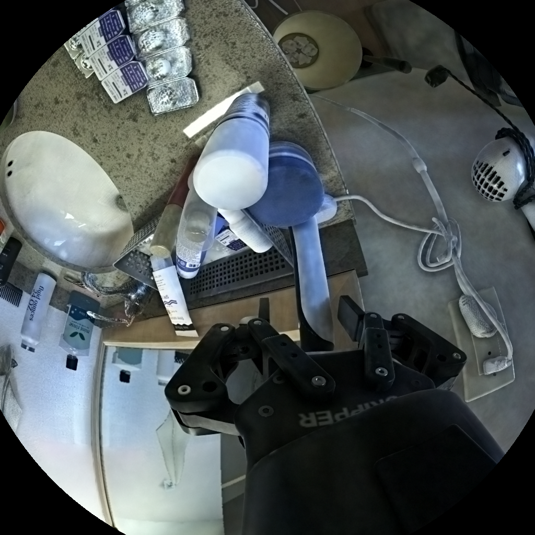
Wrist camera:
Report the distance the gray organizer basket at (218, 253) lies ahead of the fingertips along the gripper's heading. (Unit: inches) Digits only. 6.9
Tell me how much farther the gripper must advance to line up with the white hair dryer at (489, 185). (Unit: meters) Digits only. 0.007
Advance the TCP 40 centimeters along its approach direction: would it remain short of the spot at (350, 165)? no
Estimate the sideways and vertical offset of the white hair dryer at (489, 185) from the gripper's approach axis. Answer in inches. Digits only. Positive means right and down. (+10.0, -5.4)
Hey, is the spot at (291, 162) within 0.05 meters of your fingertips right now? no
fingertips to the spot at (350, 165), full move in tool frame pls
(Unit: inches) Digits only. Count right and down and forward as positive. (+5.1, -6.8, +8.7)
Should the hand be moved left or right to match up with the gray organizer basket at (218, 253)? left
